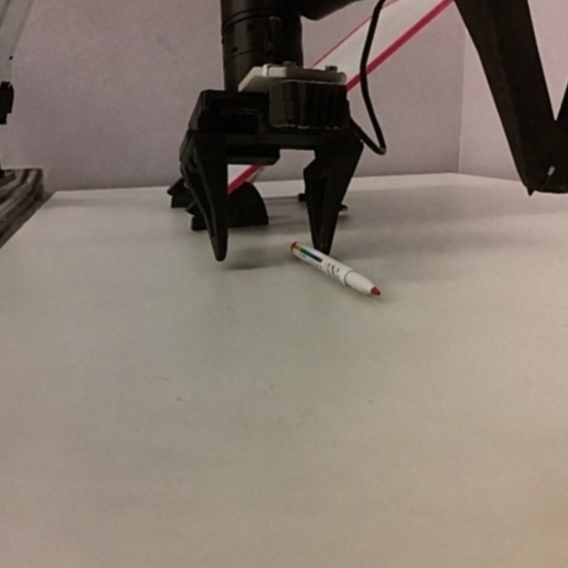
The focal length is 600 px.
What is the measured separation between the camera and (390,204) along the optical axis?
0.705 m

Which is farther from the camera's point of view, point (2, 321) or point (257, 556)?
point (2, 321)

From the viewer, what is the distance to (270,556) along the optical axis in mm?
131

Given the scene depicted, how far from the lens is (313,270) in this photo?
0.390 meters

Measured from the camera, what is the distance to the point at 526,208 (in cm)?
64.2

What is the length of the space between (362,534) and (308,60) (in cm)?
98.4

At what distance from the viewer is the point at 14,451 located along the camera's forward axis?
0.177m

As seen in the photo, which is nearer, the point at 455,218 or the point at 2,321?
the point at 2,321

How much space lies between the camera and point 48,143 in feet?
3.105

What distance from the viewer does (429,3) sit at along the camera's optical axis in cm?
56.0

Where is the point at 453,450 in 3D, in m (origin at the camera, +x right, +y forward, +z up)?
(0.049, 0.173, -0.048)

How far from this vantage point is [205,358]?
24.6cm

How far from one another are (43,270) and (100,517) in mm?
296

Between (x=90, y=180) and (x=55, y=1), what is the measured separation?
26.9 cm

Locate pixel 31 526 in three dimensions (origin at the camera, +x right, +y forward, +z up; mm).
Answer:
(-60, 143, -58)

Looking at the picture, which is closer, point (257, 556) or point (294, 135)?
point (257, 556)

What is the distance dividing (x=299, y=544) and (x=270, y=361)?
0.109 m
